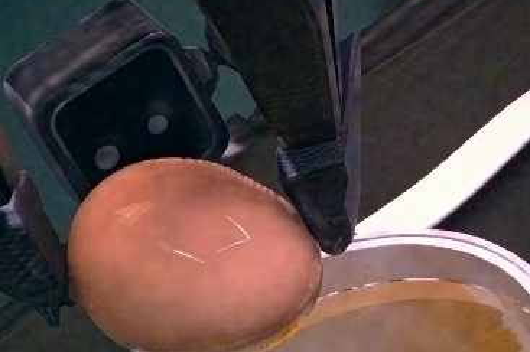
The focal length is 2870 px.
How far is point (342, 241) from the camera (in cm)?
56.7
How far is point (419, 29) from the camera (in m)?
0.884
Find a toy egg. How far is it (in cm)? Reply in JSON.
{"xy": [207, 280], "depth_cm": 55.6}
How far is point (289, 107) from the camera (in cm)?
54.2
